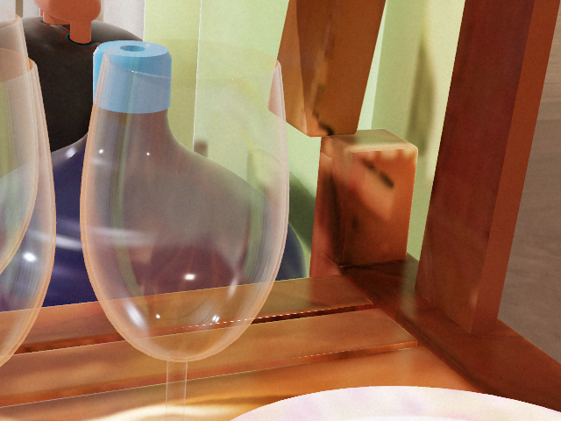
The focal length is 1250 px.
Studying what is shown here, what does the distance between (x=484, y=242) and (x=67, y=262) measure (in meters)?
0.271

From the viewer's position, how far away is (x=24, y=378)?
0.611 m

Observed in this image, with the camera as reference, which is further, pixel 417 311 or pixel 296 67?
pixel 296 67

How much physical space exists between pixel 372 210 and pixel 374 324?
0.090 meters

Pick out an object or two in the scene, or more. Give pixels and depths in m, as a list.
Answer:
- wine glass (156,133): 0.422 m

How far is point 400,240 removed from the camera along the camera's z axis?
780 millimetres

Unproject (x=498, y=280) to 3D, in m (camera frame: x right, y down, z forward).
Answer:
(0.120, 0.038, 0.684)

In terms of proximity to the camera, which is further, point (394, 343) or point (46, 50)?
point (46, 50)

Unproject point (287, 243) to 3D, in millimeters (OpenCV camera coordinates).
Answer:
(5, 23, 869)

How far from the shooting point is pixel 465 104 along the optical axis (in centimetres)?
68.9

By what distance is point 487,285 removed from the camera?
68.2 cm

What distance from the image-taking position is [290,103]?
78.3cm

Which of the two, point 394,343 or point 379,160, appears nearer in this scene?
point 394,343

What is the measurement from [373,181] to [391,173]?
0.013m

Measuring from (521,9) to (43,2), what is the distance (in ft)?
2.473

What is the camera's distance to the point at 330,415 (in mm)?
467

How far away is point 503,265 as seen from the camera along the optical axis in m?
0.682

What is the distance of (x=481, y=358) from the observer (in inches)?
26.00
